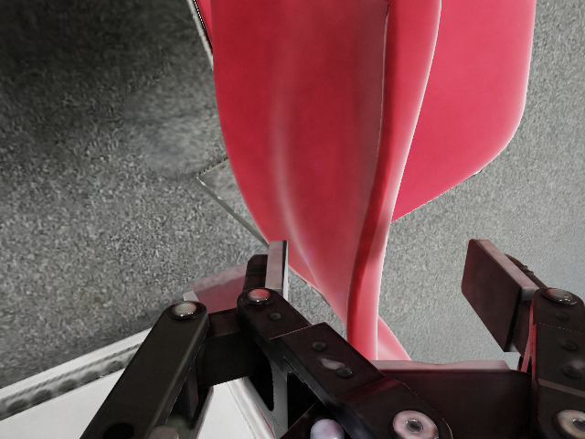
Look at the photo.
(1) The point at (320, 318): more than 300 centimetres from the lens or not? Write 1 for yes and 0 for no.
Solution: 0
